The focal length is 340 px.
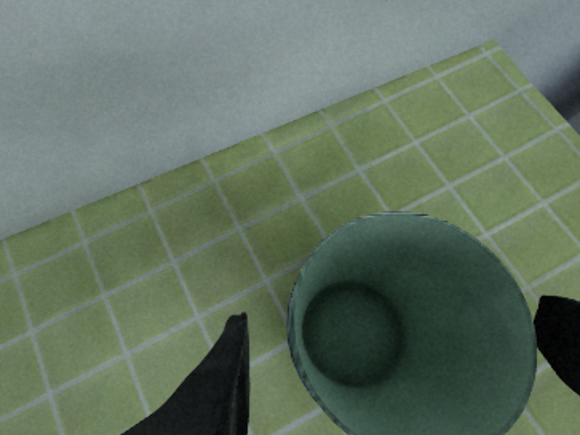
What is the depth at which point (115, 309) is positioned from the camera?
0.649 feet

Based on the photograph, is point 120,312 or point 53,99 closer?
point 53,99

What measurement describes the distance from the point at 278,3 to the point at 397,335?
0.572ft

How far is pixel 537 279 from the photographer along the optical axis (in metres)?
0.22

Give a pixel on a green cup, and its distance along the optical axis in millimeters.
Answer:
[389, 351], 179 millimeters

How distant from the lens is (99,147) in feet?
0.60

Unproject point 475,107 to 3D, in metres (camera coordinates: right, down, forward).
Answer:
(0.135, -0.079, 0.268)

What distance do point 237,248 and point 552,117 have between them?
0.812ft

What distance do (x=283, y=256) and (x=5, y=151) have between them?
0.16 meters

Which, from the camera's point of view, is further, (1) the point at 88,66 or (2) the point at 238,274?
(2) the point at 238,274

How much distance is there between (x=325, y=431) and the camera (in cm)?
18.3

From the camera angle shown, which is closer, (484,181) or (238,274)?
(238,274)

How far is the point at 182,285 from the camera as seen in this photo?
206 mm

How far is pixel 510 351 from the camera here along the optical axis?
115mm

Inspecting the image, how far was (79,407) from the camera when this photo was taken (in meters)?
0.18

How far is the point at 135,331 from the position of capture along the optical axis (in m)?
0.19

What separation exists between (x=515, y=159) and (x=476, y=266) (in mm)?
167

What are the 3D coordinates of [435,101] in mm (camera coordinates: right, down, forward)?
(106, -85, 268)
